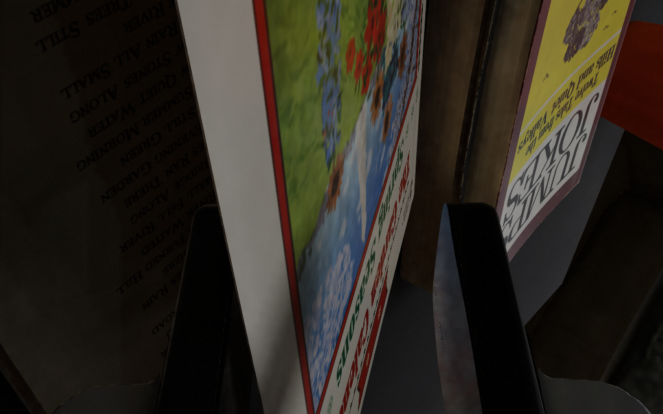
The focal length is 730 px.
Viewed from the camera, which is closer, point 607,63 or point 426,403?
point 607,63

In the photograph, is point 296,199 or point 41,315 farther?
point 41,315

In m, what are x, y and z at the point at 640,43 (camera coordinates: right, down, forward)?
(0.168, -0.089, 0.396)

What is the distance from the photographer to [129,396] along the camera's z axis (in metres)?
0.080

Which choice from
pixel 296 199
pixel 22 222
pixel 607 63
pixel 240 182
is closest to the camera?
pixel 240 182

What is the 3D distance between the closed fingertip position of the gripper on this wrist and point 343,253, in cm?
2.2

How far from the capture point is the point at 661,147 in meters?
0.408

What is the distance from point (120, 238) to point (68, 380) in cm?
3.1

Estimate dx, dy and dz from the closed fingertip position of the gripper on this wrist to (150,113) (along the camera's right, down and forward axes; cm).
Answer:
(-3.5, -2.3, 2.2)

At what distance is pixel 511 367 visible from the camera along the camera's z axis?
0.079 meters

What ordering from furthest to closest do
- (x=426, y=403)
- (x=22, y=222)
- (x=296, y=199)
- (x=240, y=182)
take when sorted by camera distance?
(x=426, y=403) → (x=22, y=222) → (x=296, y=199) → (x=240, y=182)

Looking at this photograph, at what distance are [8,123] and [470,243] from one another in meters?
0.069

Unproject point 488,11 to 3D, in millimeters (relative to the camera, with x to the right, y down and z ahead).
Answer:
(46, -57, 211)

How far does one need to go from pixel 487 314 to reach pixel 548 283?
1.751 ft

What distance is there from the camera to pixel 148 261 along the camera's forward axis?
14.7cm

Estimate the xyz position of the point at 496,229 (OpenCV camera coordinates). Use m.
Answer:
(0.021, 0.003, 0.095)

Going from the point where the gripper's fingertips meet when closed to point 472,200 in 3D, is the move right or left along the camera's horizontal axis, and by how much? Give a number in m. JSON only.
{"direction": "right", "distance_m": 0.047}

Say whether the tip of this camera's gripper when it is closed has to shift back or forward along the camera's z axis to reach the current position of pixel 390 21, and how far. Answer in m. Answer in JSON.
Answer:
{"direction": "forward", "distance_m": 0.032}

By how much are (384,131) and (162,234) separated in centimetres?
5.1

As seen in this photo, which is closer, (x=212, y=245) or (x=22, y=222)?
(x=212, y=245)

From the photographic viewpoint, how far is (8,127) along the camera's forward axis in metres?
0.107

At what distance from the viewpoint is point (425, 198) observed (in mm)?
265

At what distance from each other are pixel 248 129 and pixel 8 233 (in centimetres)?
6.4

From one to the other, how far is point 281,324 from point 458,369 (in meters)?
0.023

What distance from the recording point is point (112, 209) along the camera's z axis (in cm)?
13.2

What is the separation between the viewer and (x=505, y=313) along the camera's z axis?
8.4cm

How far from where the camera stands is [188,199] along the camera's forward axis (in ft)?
0.487
